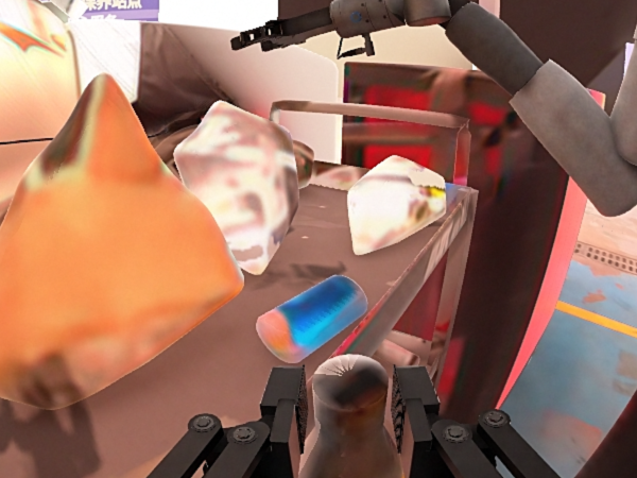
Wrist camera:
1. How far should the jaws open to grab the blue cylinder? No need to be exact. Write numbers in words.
four centimetres
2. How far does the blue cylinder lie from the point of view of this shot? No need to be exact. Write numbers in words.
twenty-four centimetres
